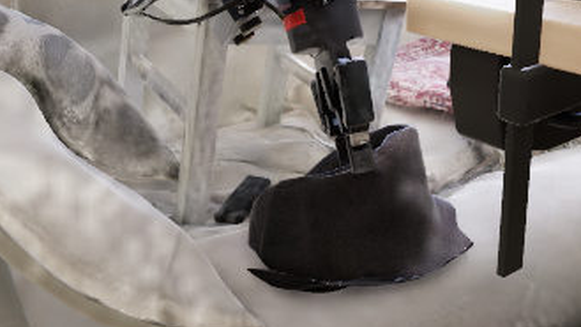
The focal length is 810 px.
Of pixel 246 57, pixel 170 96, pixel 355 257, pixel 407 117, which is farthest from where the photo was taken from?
pixel 246 57

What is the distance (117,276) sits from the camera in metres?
0.658

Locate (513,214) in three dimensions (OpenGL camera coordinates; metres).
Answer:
(0.133, -0.030, -0.477)

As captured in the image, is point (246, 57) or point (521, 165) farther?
point (246, 57)

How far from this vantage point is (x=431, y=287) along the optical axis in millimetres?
782

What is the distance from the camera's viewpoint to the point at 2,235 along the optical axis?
0.590 m

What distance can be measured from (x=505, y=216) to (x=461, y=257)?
0.347 meters

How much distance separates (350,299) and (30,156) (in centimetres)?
31.7

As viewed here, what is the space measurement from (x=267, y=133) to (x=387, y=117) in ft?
0.654

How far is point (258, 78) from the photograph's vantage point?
4.337ft

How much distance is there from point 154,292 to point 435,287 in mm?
273

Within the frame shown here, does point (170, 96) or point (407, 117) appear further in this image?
point (407, 117)

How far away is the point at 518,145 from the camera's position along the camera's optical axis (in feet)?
1.510

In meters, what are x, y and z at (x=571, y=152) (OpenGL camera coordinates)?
(0.369, 0.014, -1.045)

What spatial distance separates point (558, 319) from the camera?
2.668 ft

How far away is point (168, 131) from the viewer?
4.133 feet

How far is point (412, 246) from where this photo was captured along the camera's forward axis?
2.630 ft
